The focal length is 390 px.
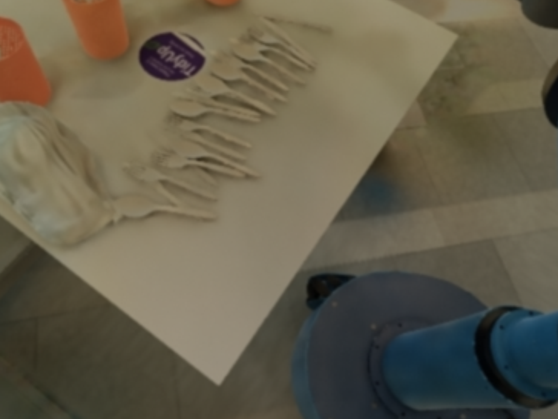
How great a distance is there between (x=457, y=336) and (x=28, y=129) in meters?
0.76

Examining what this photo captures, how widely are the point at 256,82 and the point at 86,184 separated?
331 mm

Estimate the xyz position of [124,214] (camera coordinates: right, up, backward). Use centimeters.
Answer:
(-22.6, -0.7, -54.2)

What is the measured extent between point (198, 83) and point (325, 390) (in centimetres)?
74.7

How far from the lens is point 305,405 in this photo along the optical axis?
3.229 feet

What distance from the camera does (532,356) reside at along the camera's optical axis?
1.851ft

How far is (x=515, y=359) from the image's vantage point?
59.5 cm

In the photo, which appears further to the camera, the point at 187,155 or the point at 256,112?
the point at 256,112

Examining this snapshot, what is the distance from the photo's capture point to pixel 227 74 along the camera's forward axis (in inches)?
27.32

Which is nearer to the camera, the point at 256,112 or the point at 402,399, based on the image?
the point at 256,112

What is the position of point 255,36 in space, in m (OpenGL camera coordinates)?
(-0.051, 0.323, -0.741)

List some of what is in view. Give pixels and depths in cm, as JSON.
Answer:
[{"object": "beige utensil", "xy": [177, 106], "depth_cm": 64.2}, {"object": "orange mesh cup", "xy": [20, 74], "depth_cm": 54.3}]

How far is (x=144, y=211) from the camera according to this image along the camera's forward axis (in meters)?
0.55

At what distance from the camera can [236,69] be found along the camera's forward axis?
690 millimetres

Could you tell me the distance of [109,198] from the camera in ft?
1.81

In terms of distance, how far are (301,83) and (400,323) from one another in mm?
667

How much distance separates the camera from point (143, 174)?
57.9 centimetres

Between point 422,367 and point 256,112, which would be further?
point 422,367
